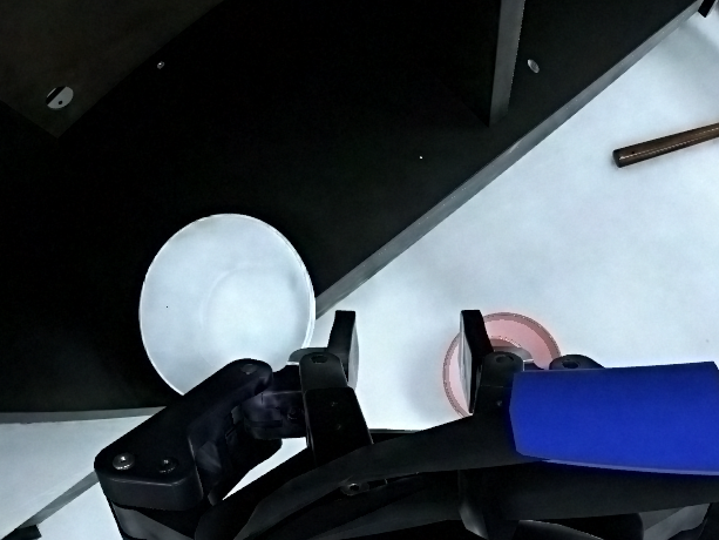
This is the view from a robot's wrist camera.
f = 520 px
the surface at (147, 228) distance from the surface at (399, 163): 199 millimeters
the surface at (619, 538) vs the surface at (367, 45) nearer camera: the surface at (619, 538)
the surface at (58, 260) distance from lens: 304 millimeters
